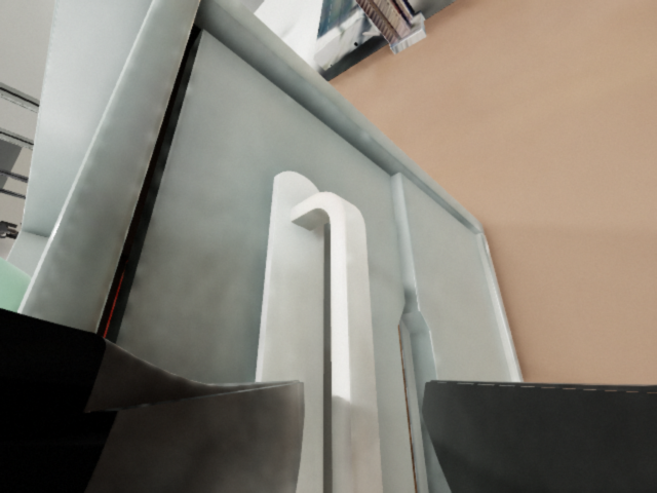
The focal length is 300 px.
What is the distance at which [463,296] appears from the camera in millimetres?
237

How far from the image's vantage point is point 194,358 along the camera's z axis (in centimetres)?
8.7

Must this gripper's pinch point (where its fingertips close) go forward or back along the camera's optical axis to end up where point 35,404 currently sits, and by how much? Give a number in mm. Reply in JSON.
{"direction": "back", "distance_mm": 61}

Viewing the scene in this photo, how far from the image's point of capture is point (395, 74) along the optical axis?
0.516 m

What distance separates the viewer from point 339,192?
0.169 metres

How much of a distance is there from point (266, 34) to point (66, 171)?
0.622 ft

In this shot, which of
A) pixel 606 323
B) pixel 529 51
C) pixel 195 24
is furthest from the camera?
pixel 529 51

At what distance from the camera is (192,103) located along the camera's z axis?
0.375ft

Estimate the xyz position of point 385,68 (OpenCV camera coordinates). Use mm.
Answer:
(104, -324, 538)

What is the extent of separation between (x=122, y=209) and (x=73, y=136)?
6.84 inches

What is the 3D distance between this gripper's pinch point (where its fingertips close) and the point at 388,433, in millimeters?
70

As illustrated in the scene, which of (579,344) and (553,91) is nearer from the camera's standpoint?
(579,344)

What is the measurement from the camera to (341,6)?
641 millimetres

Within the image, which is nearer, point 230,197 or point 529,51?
point 230,197

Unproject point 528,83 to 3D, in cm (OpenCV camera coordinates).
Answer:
(23.1, -18.8, 34.3)

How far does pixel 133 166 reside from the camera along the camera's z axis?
0.262 feet

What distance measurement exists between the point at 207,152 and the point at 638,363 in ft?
1.049

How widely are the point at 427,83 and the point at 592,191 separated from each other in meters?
0.288

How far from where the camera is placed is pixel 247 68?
144 mm

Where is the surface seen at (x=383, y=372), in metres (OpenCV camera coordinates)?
(0.027, 0.063, 0.148)

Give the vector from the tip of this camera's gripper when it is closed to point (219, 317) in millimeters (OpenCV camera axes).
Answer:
(-45, -20, 11)

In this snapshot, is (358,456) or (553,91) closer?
(358,456)

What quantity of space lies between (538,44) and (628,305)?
1.005 feet

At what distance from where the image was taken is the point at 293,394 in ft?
0.198

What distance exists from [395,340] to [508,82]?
368 millimetres

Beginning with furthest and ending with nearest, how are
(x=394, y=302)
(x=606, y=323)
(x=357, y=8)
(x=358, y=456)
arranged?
1. (x=357, y=8)
2. (x=606, y=323)
3. (x=394, y=302)
4. (x=358, y=456)

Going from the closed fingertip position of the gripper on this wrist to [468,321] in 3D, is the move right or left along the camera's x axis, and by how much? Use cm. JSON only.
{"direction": "right", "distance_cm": 9.8}
